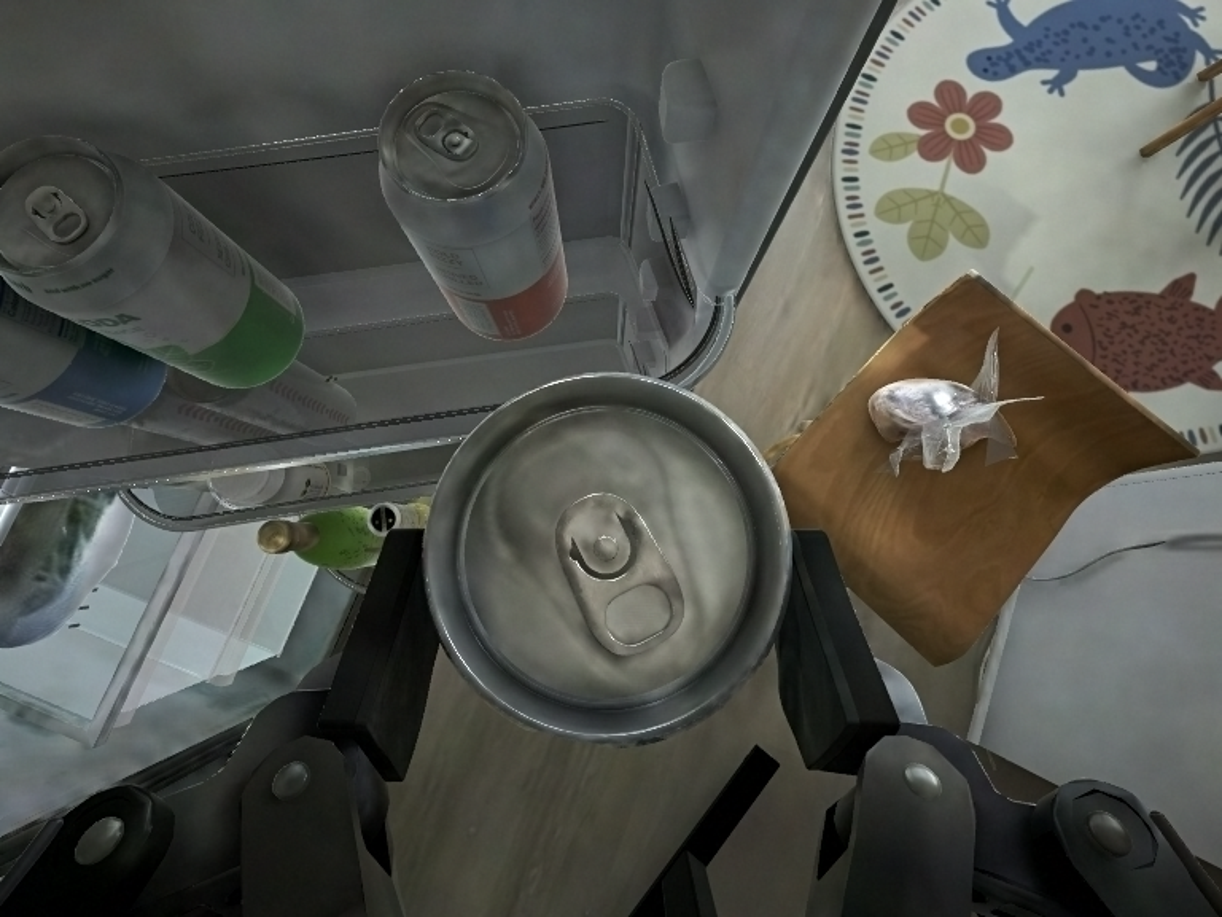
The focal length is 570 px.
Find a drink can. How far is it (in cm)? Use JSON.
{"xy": [613, 591], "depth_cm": 8.6}
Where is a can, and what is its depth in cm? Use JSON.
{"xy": [143, 234], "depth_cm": 21.0}
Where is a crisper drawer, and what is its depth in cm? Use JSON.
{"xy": [221, 602], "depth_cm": 92.5}
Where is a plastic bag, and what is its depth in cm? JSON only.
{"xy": [945, 427], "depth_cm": 57.5}
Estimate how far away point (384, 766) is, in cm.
8.6
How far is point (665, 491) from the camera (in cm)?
9.0
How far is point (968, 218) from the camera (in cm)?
150.2
